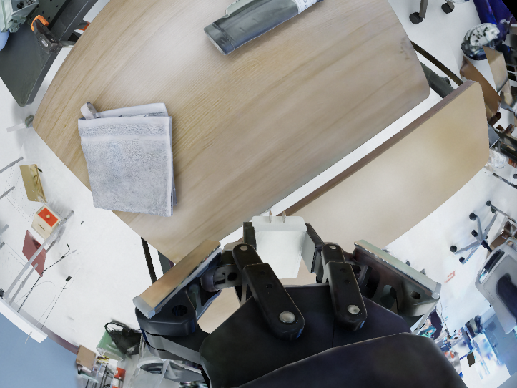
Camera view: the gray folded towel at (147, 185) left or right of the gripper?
Left.

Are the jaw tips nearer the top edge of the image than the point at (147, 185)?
No.

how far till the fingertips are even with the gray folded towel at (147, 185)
19.7 centimetres.

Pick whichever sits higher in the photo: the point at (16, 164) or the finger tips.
The point at (16, 164).

